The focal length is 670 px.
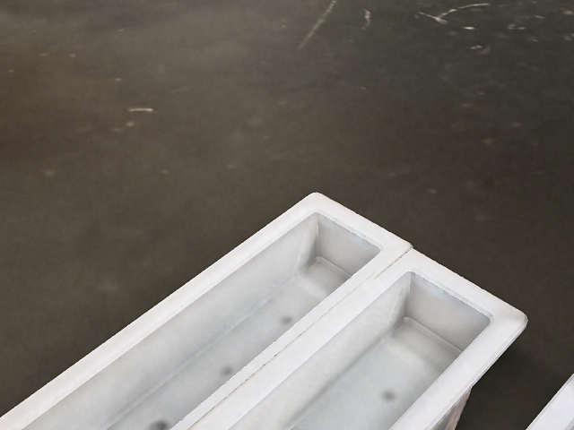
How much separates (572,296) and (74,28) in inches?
11.51

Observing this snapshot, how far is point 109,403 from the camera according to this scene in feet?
0.49

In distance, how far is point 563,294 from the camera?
0.20 m

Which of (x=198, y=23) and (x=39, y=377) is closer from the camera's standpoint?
(x=39, y=377)

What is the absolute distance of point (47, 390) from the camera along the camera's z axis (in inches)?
5.54

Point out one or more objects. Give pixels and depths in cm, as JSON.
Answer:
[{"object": "narrow white container", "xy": [233, 329], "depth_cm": 16.9}]

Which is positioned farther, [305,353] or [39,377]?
[39,377]

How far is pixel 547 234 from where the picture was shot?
21.9cm

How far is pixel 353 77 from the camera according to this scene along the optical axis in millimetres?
305

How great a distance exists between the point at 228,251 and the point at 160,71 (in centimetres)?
13.5

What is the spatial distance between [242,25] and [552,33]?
0.506ft

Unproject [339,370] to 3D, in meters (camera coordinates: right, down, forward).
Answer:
(0.012, 0.035, 0.153)

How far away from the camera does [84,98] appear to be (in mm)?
311

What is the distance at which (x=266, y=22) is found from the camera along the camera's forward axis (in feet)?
1.17

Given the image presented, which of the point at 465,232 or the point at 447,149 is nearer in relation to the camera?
the point at 465,232

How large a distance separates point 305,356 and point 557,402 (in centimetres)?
5.0

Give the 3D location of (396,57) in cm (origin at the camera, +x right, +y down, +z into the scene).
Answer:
(5.2, -7.4, 31.6)

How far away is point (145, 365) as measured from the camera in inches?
6.04
